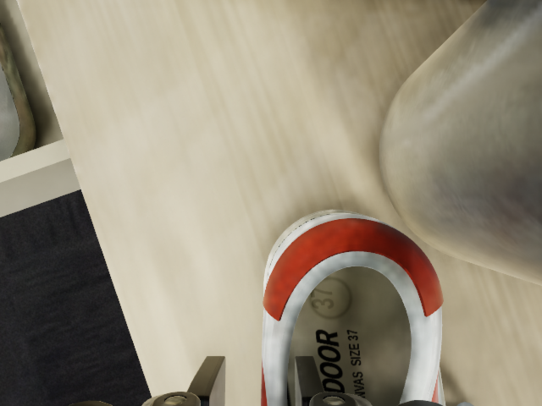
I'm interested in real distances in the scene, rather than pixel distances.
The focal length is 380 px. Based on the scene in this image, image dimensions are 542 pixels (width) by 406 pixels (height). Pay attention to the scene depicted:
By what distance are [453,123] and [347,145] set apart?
0.076 metres

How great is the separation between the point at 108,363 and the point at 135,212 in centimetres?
107.8

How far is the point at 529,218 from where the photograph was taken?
0.254ft

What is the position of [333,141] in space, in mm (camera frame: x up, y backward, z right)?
(28, -171, 28)

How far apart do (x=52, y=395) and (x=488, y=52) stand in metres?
1.332

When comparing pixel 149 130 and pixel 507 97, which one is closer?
pixel 507 97

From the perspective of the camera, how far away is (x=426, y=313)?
4.15 inches

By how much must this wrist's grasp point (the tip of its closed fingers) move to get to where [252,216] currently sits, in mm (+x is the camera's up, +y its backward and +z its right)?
(59, -38, -4)

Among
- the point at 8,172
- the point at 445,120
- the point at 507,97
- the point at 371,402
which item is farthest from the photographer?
the point at 8,172

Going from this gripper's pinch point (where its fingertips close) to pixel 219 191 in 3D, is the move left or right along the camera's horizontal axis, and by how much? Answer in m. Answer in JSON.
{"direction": "left", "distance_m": 0.020}

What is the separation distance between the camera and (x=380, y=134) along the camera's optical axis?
0.170m

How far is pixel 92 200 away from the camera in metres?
0.175

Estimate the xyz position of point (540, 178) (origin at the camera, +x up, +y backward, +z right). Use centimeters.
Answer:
(0.5, -6.9, 4.9)

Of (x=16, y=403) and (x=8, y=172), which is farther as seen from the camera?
(x=16, y=403)

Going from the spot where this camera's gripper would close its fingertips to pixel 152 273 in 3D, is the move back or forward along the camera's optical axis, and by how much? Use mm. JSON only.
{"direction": "forward", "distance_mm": 39}

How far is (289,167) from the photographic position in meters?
0.172

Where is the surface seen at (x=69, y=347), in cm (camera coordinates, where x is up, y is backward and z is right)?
(-41.1, -107.2, -57.5)

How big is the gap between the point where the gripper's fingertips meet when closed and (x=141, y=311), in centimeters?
7.0

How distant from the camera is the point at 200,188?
173 mm

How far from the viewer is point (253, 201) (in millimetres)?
173

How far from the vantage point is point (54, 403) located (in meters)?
1.074

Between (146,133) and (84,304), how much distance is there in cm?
106.3

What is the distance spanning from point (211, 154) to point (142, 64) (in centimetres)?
5.2

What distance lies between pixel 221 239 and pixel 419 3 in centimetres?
14.0

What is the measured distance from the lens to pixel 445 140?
0.101m

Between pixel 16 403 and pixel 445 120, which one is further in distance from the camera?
pixel 16 403

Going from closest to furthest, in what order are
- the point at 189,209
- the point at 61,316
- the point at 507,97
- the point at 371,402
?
the point at 507,97 → the point at 371,402 → the point at 189,209 → the point at 61,316
